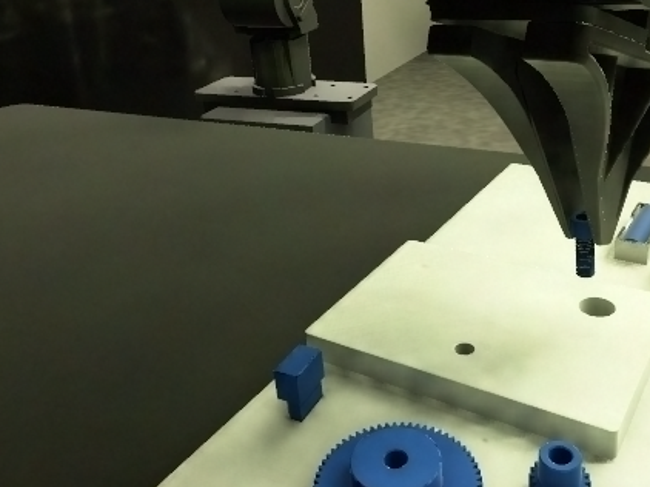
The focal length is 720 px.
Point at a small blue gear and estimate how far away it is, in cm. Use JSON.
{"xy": [559, 481], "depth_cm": 25.2}
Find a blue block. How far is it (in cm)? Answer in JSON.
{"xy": [294, 370], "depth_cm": 30.6}
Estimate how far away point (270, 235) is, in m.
0.498
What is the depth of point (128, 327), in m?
0.404
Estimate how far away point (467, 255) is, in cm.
41.1
